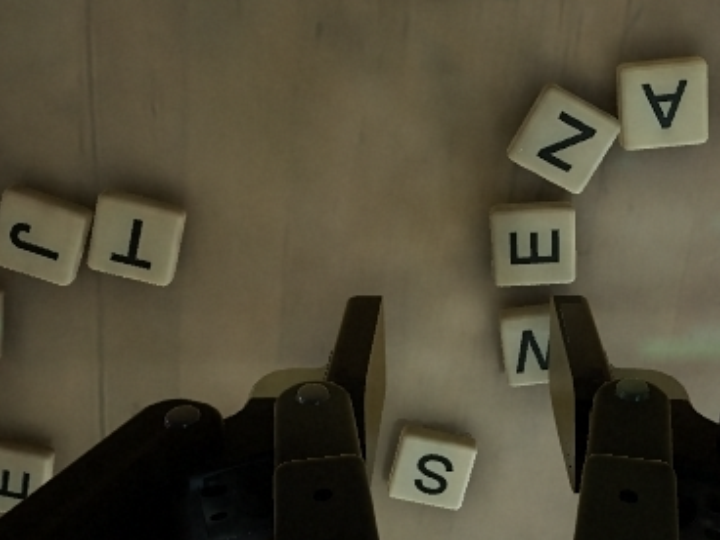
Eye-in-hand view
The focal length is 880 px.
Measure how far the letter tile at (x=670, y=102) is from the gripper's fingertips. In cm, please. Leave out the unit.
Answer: 6.6
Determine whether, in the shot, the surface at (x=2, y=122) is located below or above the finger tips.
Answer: above
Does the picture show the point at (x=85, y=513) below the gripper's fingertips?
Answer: yes
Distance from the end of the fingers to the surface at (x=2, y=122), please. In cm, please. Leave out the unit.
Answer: 11.3
